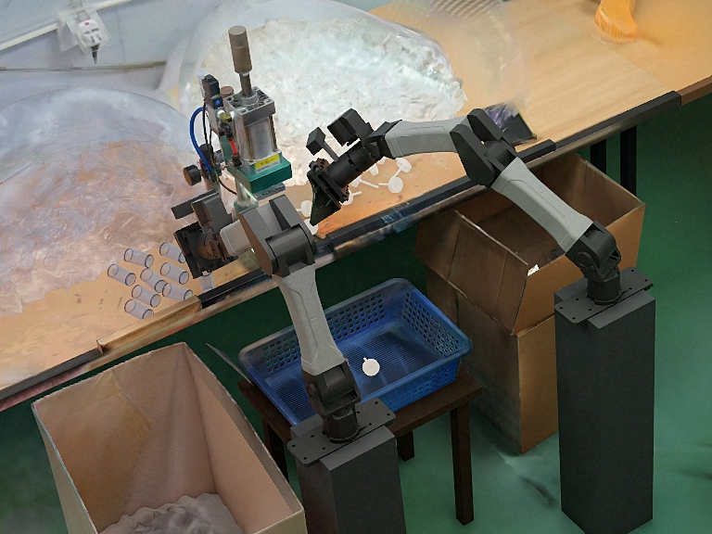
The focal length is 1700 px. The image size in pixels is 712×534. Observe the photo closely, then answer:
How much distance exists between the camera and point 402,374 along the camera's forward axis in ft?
11.510

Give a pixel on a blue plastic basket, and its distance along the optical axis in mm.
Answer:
(396,375), 3506 mm

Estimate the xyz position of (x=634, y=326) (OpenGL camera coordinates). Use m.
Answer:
(0.542, -0.116, -3.316)

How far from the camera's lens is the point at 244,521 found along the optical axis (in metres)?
3.570

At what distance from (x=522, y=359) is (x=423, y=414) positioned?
14.09 inches

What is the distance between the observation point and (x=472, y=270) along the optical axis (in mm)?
3697

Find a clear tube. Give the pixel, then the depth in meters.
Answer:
(146, 295), 3.428 meters

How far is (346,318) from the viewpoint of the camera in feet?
11.694

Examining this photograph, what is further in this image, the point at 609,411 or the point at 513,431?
the point at 513,431

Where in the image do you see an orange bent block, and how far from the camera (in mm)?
[610,23], 4020 mm

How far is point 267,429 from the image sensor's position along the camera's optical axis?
11.730 feet

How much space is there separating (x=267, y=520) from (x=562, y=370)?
668 millimetres

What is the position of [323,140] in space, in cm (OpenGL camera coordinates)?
(-6.8, 26.0, -349.4)

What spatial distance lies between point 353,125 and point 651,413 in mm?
847

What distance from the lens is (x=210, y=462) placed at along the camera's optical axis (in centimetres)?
365.1

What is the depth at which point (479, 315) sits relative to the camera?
3764 millimetres

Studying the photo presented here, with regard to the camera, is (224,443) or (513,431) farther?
(513,431)

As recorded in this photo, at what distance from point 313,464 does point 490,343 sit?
31.34 inches

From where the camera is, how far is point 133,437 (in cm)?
350.8
